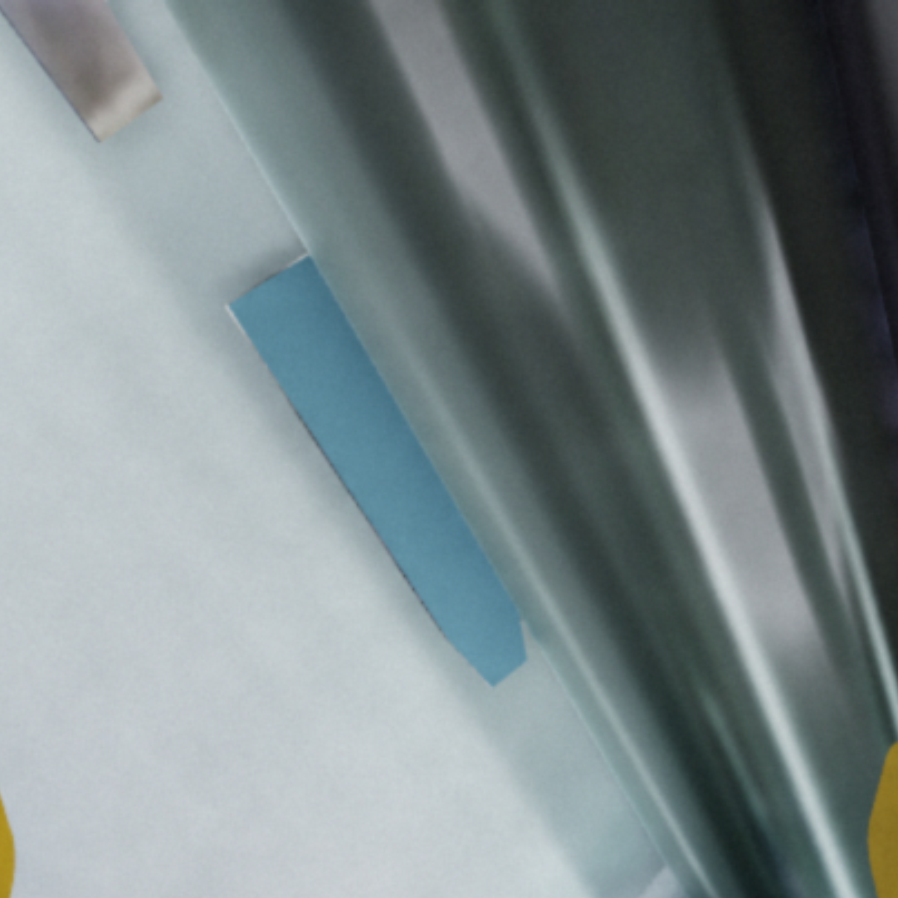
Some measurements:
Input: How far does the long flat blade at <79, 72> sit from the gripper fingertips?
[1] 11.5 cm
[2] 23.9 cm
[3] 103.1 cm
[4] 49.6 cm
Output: 1
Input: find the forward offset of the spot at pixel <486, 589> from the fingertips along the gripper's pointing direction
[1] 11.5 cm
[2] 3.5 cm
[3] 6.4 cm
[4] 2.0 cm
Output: 1
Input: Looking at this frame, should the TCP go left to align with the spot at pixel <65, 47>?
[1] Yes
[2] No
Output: 1
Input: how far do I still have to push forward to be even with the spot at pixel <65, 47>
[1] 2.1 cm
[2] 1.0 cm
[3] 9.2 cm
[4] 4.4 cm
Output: 3
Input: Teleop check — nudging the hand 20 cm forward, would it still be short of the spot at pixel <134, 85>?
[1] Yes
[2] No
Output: 2
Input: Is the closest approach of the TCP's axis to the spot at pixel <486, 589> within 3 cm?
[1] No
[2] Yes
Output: 1
